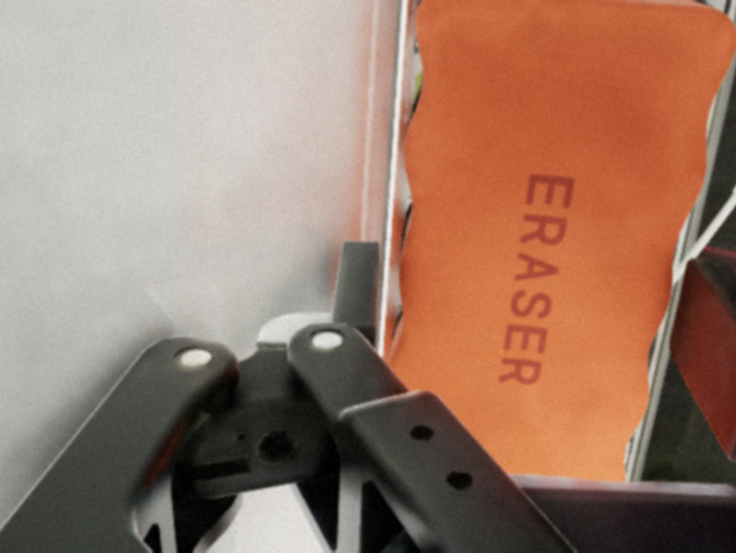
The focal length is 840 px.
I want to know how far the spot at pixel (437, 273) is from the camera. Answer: 0.17 meters
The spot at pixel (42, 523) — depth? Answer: 0.09 meters
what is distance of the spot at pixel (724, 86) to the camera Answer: 0.94 meters
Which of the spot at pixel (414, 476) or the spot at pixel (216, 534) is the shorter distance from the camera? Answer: the spot at pixel (414, 476)
